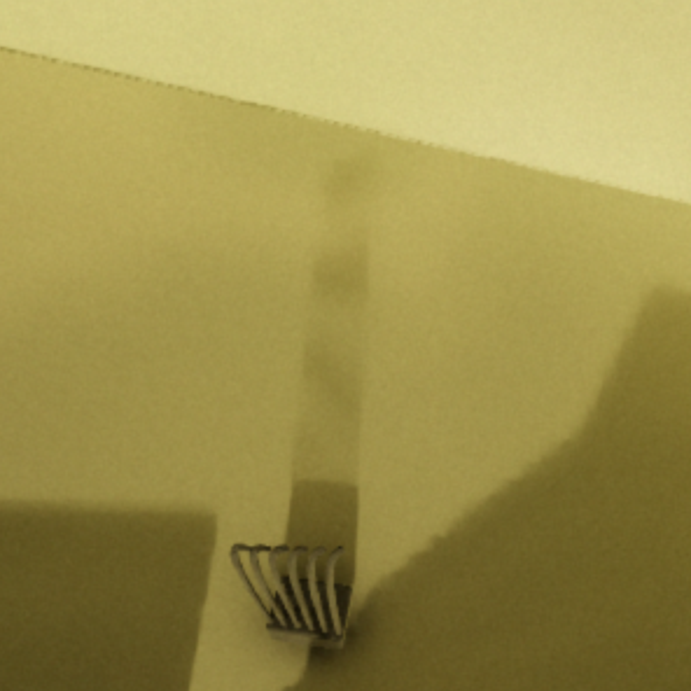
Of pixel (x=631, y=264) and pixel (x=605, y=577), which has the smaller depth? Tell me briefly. Of pixel (x=631, y=264) and pixel (x=605, y=577), the lower depth value goes to pixel (x=605, y=577).
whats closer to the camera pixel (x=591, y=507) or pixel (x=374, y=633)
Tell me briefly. From the camera's viewpoint, the closer of pixel (x=591, y=507) and pixel (x=374, y=633) is pixel (x=374, y=633).
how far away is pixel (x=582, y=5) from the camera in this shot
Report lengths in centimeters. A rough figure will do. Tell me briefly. Measured from the camera, pixel (x=582, y=5) is 24 cm away.
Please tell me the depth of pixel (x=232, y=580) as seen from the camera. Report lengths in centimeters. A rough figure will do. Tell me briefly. In this image, the depth of pixel (x=232, y=580) is roughly 13 cm.
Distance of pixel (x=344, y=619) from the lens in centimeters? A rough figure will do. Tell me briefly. Relative to the camera, pixel (x=344, y=619) sits at a depth of 12 cm.
